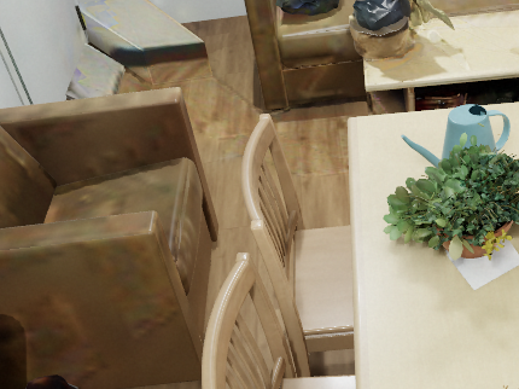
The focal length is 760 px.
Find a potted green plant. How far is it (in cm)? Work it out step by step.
Position in the image: (462, 202)
Edge pixels: (481, 257), (485, 145)
Apparent span = sqrt((485 - 481)^2 + (257 - 145)^2) = 112 px
Actual span: about 24.5 cm
Distance = focal length * actual span / apparent span = 760 * 24.5 / 112 = 166.2 cm
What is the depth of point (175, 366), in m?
2.338
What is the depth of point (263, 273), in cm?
276.2
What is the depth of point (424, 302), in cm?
159.5
